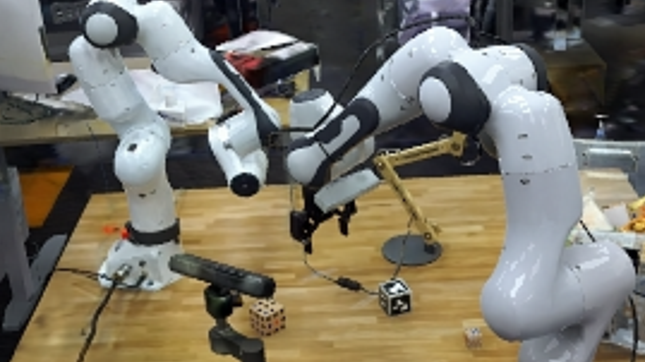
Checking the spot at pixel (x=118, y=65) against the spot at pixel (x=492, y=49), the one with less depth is the spot at pixel (x=492, y=49).
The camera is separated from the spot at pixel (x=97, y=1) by 2.01 meters.
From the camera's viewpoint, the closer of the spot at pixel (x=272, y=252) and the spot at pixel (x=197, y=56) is the spot at pixel (x=197, y=56).
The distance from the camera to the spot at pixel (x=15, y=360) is 2.06 meters.
